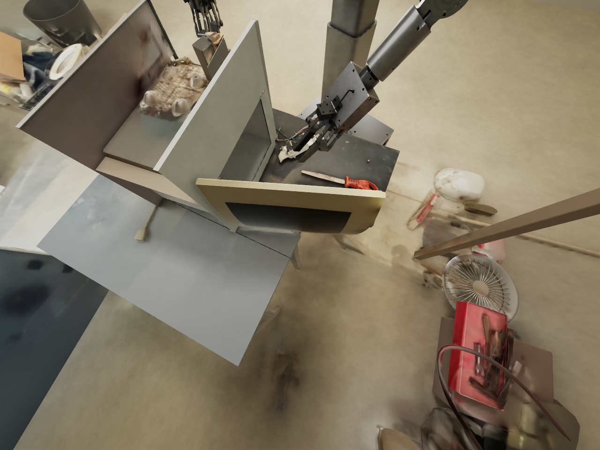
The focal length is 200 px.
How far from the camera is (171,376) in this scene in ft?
3.789

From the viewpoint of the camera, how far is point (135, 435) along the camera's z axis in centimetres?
107.6

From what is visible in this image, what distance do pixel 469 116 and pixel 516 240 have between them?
1.067 m

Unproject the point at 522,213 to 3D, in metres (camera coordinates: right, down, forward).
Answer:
(1.567, -0.084, 1.402)

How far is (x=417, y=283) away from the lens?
50.27 inches

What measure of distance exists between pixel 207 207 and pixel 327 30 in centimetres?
82.8

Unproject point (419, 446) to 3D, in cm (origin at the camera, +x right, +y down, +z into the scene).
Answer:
(59.7, 110.6, 99.1)

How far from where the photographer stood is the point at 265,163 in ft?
2.069

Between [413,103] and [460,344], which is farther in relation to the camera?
[413,103]

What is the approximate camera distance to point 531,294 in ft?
4.067

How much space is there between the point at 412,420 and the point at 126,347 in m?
1.691

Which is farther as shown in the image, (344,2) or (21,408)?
(21,408)

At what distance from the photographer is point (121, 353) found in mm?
1198

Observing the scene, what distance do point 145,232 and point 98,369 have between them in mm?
1260

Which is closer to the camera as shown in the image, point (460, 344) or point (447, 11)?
point (447, 11)

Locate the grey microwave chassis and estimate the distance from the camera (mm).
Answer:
[176, 129], 437 mm

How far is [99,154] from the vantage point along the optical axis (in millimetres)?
426

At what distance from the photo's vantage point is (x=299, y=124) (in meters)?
0.702
